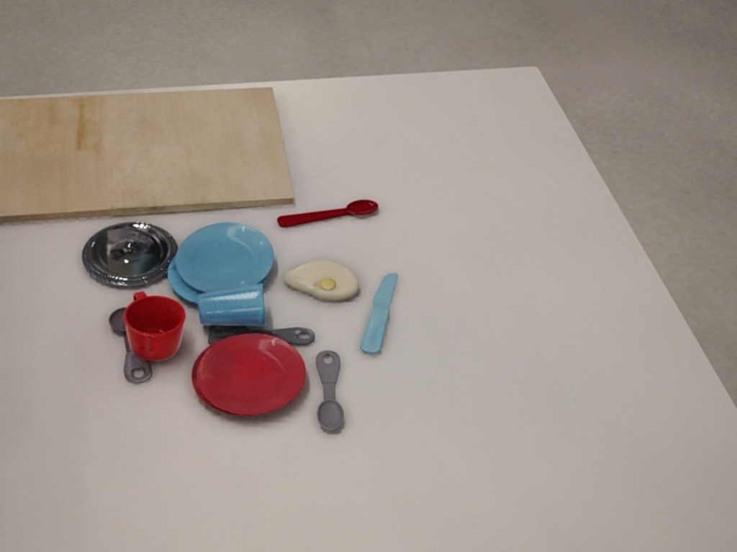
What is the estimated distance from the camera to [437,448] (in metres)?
0.97

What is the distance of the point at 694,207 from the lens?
2455mm

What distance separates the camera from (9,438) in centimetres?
95.0

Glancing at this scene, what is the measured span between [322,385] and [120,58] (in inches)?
75.73

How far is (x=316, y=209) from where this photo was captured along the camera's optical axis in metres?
1.21

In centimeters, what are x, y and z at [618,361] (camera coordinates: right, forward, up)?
(24.3, 106.8, -8.3)

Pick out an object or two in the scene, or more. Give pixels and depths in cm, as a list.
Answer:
- blue cup (236, 306): 103.9 cm
- silver pot lid (106, 253): 111.7 cm
- red spoon (355, 208): 120.7 cm
- blue plate (215, 244): 113.6 cm
- red mug (153, 338): 99.5 cm
- red plate (256, 381): 100.7 cm

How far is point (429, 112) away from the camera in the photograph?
1.36m

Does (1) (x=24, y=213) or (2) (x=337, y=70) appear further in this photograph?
(2) (x=337, y=70)

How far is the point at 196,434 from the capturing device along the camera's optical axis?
38.06 inches

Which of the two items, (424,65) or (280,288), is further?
(424,65)

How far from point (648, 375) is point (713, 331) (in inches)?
46.63

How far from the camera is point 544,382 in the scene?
1.04 metres

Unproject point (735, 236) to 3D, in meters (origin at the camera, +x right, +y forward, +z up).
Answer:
(0.800, 2.391, 0.087)

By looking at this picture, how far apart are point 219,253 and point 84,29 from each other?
1.89 m

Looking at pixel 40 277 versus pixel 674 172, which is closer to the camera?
pixel 40 277

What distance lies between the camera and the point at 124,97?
1.31 m

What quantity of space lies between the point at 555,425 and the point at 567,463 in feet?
0.14
